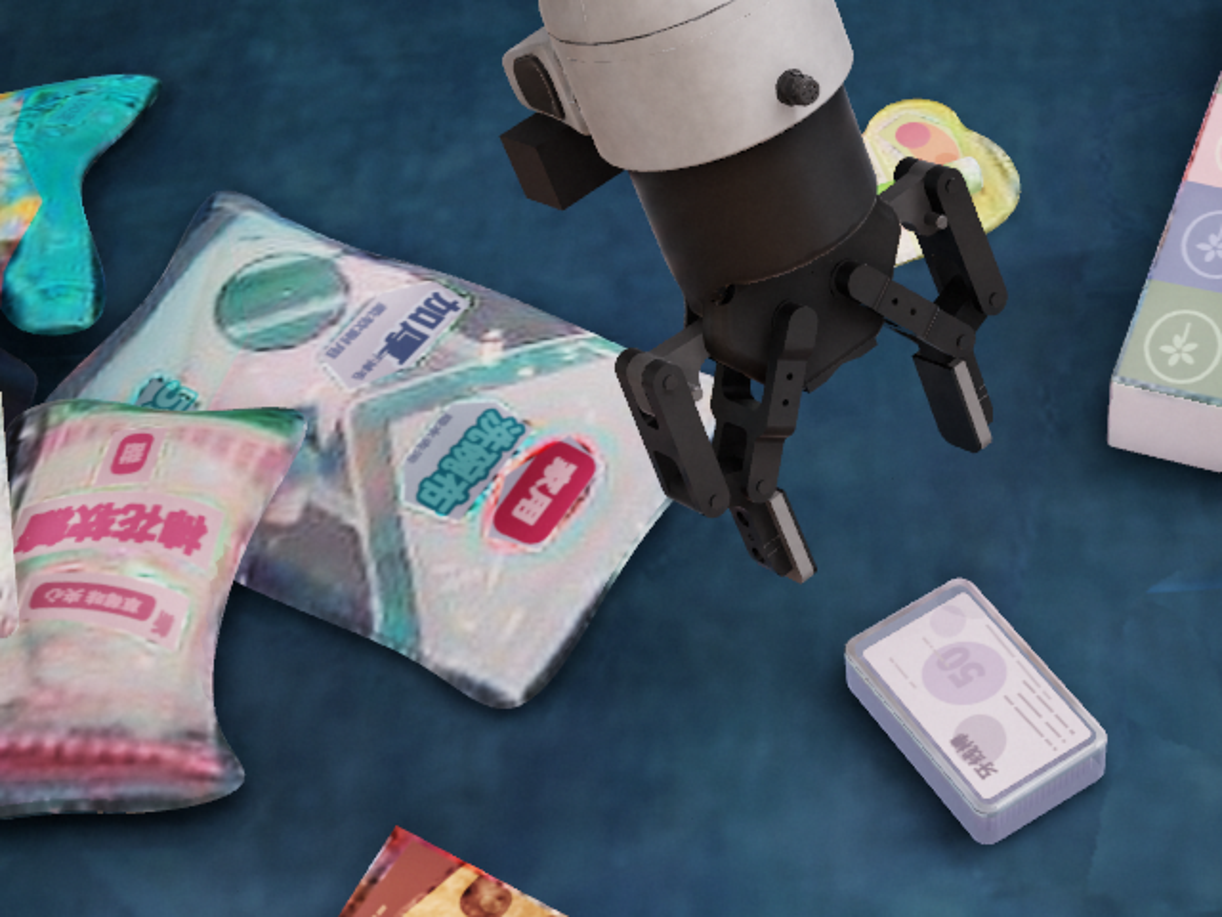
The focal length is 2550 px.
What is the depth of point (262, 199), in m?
1.17
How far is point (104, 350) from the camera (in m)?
1.11
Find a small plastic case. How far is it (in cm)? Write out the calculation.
Location: (986, 673)
Edge pixels: (896, 611), (1056, 806)
Apparent size = √((1056 - 896)² + (806 - 611)²) = 252 px
Physical size ≈ 9.4 cm
Depth = focal length × physical size / apparent size = 2550 × 9.4 / 252 = 95.1 cm
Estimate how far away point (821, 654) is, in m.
0.98
